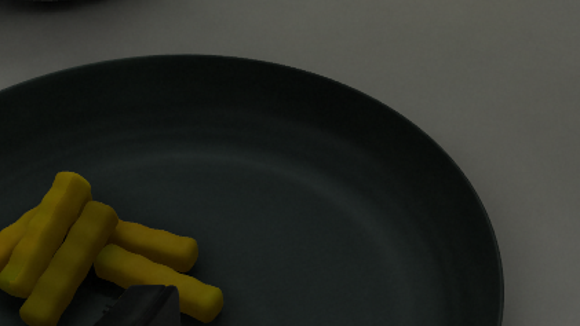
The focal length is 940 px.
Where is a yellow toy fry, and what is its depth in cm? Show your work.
Pixel: (132, 270)
Endpoints: (96, 255), (220, 309)
Size in the image = √((220 − 96)² + (309 − 255)²) = 135 px
Actual size ≈ 5.4 cm
Depth = focal length × actual size / size in the image = 940 × 5.4 / 135 = 37.6 cm
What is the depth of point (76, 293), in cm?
37.2
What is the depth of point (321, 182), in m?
0.428
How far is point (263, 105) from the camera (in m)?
0.441
